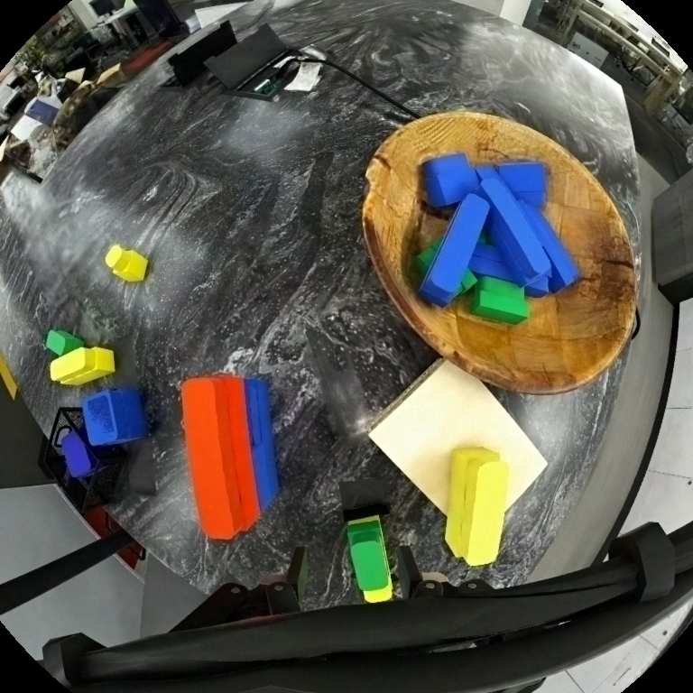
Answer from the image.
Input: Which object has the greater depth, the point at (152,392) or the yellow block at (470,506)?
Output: The point at (152,392).
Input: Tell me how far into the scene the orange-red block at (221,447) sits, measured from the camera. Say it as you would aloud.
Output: One hundred ninety-five millimetres.
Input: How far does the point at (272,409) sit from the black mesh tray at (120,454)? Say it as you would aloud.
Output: Two hundred thirty-one millimetres.
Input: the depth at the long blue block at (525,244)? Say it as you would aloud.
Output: Two hundred seventy-two millimetres.
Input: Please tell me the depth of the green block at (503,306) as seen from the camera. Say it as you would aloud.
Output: Three hundred one millimetres.
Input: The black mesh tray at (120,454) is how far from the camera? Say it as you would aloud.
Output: Three hundred ten millimetres.
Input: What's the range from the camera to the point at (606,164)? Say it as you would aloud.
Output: Three hundred seventy-seven millimetres.
